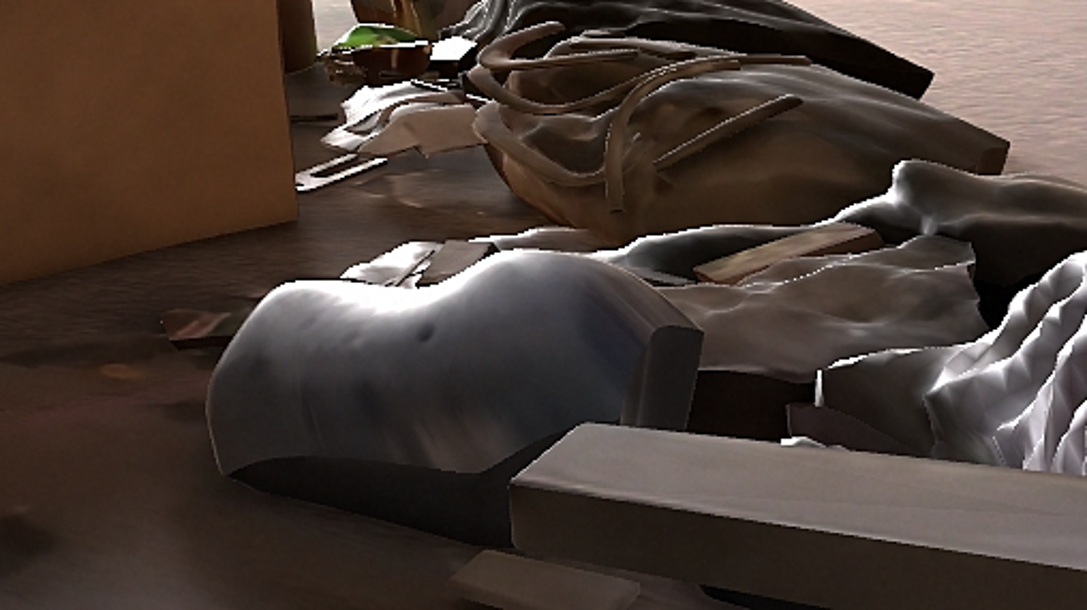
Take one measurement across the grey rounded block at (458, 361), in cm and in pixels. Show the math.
Actual size ~ 9.1 cm
Edges: (416, 528), (484, 259)
Size in pixels = sqrt((484 - 416)**2 + (528 - 259)**2) = 277 px
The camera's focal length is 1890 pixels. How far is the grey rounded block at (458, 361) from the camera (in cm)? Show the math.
Distance from the camera = focal length * actual size / size in pixels = 1890 * 9.1 / 277 = 62.1 cm
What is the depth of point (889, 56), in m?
1.19
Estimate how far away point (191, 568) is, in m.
0.58
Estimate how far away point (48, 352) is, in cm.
77.0
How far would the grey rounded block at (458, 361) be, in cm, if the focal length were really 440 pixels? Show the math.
Distance from the camera = focal length * actual size / size in pixels = 440 * 9.1 / 277 = 14.5 cm
